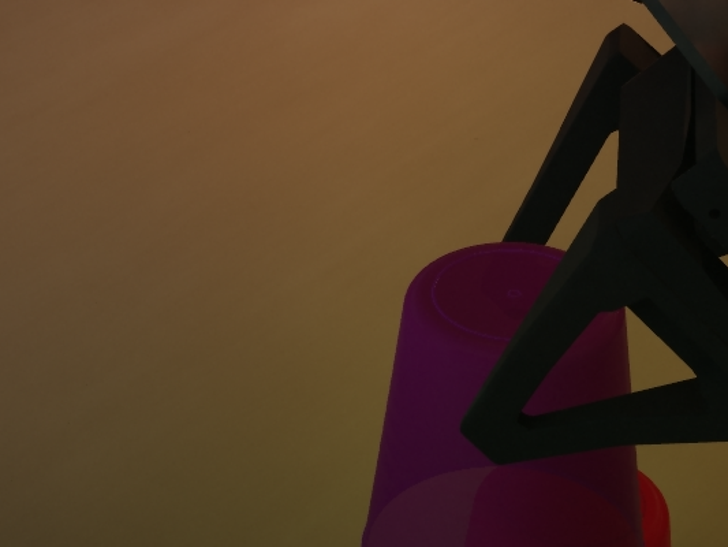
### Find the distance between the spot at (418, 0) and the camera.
1.092 m

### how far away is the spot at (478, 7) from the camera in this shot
1.086 m

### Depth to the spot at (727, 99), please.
0.489 m

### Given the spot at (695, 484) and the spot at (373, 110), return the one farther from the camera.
The spot at (373, 110)

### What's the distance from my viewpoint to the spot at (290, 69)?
1.028 m

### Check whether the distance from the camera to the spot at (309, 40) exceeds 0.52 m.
Yes

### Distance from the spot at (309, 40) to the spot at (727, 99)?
0.579 m

